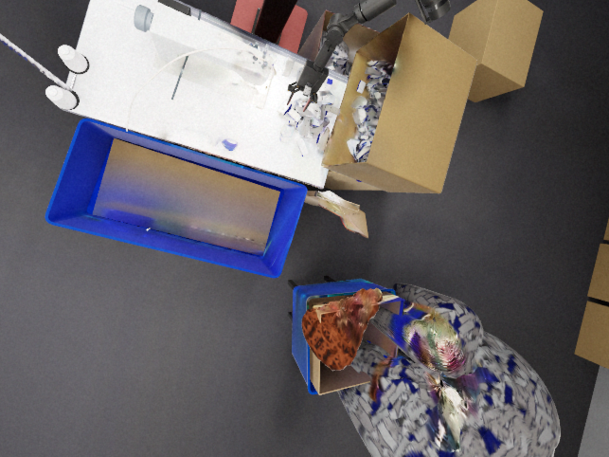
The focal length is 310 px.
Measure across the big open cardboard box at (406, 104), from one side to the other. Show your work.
Physical size ≈ 56.6 cm
Edge pixels: (346, 85), (461, 122)
Apparent size = sqrt((461 - 346)^2 + (122 - 85)^2) = 121 px
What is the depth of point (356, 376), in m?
1.689
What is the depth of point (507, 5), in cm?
224.6
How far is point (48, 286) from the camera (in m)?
1.842
